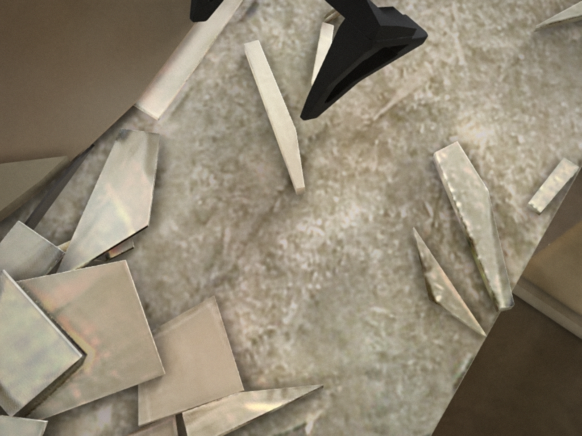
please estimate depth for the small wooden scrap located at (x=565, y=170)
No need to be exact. Looks like 85 cm.
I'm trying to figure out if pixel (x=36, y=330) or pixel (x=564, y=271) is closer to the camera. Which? I'd say pixel (x=36, y=330).
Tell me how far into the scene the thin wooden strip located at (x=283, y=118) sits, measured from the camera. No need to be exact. Its depth is about 85 cm.
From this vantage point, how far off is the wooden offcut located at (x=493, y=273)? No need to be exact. I'd estimate 83 cm.
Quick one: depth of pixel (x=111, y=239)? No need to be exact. Its depth is about 84 cm.
